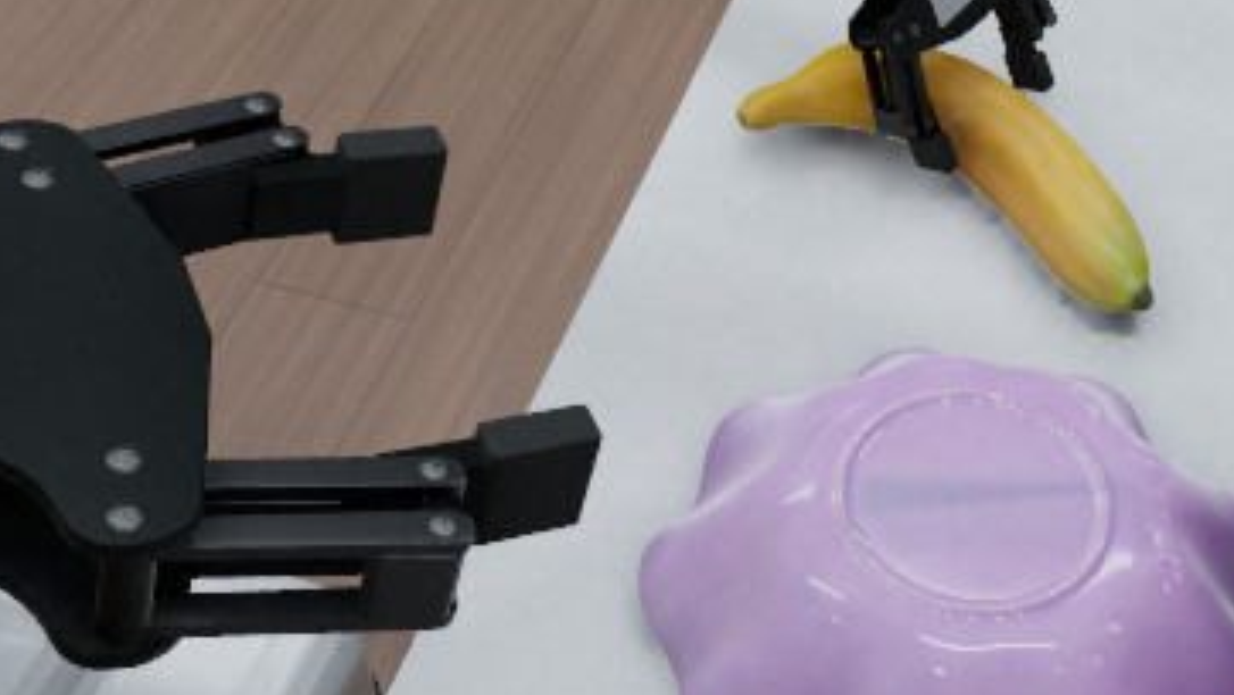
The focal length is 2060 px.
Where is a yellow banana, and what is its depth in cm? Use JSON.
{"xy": [1024, 192], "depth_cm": 84.9}
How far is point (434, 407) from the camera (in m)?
1.731
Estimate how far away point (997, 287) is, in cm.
84.5
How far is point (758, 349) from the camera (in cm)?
81.7
